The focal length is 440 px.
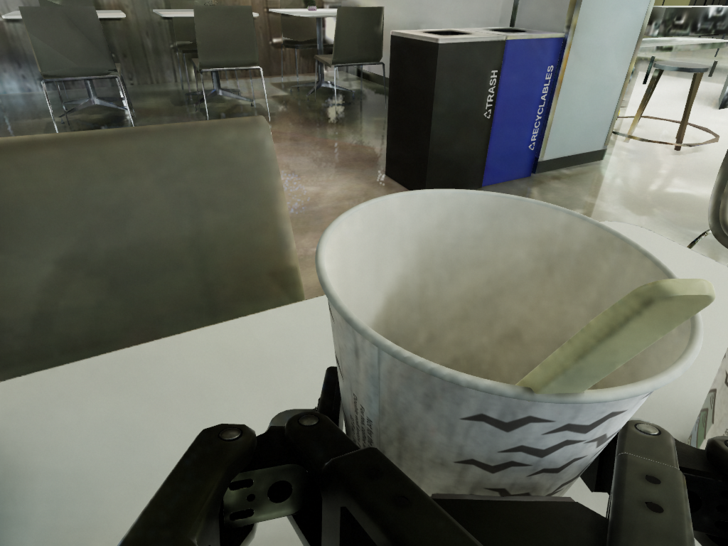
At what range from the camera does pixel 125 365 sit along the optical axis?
0.975 feet

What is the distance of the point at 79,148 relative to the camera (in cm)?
46.7

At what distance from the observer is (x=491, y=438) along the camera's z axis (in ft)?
0.272

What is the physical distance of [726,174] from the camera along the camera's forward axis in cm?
112.9

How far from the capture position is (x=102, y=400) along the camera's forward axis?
272 mm

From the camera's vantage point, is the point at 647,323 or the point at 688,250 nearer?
the point at 647,323

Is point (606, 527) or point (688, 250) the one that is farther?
point (688, 250)

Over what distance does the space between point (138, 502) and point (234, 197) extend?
0.381 m

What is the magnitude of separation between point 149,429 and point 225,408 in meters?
0.043

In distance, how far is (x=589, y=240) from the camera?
129mm

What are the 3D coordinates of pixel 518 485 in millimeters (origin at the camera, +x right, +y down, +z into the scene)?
(33, 46, 94)

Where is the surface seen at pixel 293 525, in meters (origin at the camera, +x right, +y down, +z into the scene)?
(-0.018, 0.063, 0.108)

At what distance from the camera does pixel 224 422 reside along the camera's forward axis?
260mm

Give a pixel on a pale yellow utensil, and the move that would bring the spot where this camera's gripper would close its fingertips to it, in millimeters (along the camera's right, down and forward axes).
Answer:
(649, 307), offset (2, -38, -118)

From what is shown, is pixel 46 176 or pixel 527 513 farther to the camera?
pixel 46 176

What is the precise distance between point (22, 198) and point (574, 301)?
1.780ft

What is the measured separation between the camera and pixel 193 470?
91 mm

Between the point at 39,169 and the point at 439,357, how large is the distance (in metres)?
0.490
